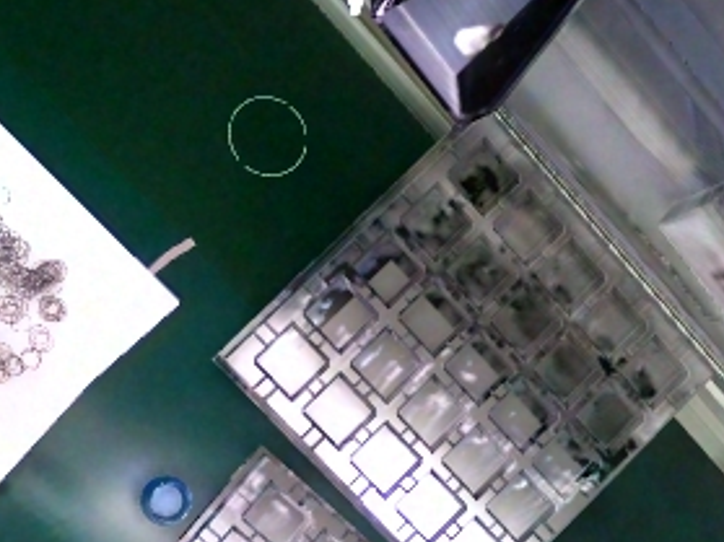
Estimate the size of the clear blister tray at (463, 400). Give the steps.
Real span ≈ 35.0 cm
Edges: (345, 230), (599, 491)
Apparent span = sqrt((599 - 345)^2 + (491 - 230)^2) = 364 px
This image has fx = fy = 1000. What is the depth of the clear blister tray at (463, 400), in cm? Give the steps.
Depth = focal length * real span / apparent span = 1000 * 35.0 / 364 = 96.2 cm
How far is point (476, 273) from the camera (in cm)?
93.6
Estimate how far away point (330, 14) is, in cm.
96.2
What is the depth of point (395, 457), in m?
0.933
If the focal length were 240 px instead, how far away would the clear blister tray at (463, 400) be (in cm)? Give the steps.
Depth = focal length * real span / apparent span = 240 * 35.0 / 364 = 23.1 cm
